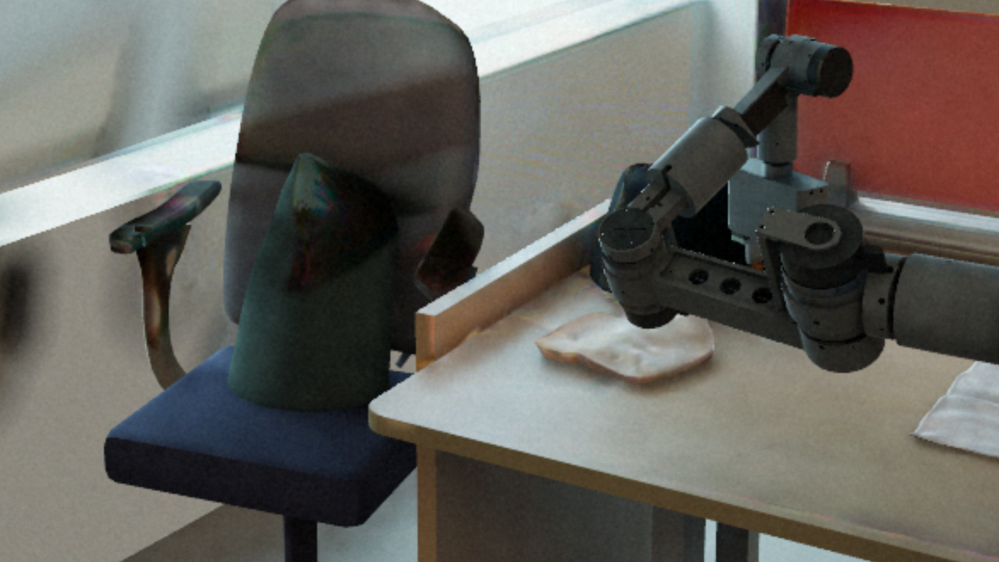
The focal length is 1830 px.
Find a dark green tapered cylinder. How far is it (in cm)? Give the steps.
Location: (295, 285)
Endpoints: (301, 412), (350, 170)
Size in pixels = sqrt((350 - 301)**2 + (412 - 170)**2) = 247 px
Real size ~ 37.3 cm
Distance from the camera = focal length * real size / size in pixels = 1830 * 37.3 / 247 = 276.4 cm
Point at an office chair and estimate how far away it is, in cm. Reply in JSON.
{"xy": [300, 470], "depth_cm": 256.1}
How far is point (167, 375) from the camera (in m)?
2.90
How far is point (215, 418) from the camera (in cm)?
272.6
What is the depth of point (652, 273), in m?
2.01
